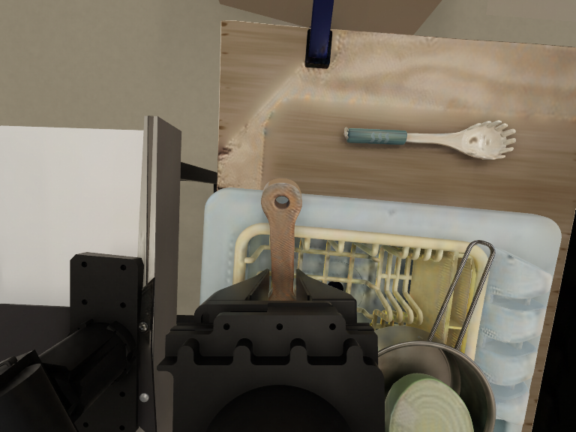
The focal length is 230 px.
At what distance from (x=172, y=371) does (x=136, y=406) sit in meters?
0.261

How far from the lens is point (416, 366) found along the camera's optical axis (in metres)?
0.177

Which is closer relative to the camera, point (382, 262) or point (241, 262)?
point (241, 262)

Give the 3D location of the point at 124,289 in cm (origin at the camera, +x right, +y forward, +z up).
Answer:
(-16.8, 23.9, -7.6)

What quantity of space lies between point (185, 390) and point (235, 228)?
10.7 centimetres

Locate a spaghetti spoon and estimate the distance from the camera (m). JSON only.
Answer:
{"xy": [479, 142], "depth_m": 0.244}

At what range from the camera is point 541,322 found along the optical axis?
159mm

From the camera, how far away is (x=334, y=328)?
89 mm

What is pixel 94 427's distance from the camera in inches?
10.05

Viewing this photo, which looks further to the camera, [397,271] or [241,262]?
[397,271]

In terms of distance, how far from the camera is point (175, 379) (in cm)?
8.2

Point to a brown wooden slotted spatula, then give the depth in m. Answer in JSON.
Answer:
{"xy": [280, 187], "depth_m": 0.139}

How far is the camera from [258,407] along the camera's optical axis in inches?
2.86

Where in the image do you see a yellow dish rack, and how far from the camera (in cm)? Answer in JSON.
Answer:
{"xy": [443, 259], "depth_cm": 17.9}

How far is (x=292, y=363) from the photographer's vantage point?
82 mm

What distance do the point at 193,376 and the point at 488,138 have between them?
0.322 m

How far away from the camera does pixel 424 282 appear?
196mm

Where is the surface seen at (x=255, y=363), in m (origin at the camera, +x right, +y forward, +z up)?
(-0.012, 0.083, -0.053)

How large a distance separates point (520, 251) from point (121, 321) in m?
0.363

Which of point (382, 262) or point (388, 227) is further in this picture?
point (382, 262)
